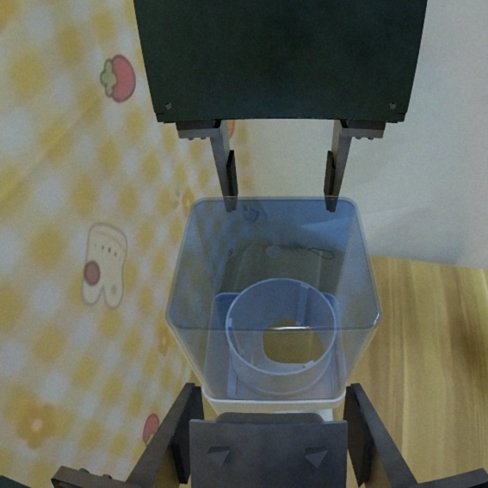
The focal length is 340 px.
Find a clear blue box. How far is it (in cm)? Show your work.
Location: (241, 257)
Edges: (167, 298), (379, 298)
Apparent size = 379 - 167 = 212 px
True size ≈ 10.6 cm
Distance from the camera = focal length × true size / apparent size = 340 × 10.6 / 212 = 17.0 cm
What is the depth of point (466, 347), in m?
0.452
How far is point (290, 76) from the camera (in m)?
0.167
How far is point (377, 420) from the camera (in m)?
0.110
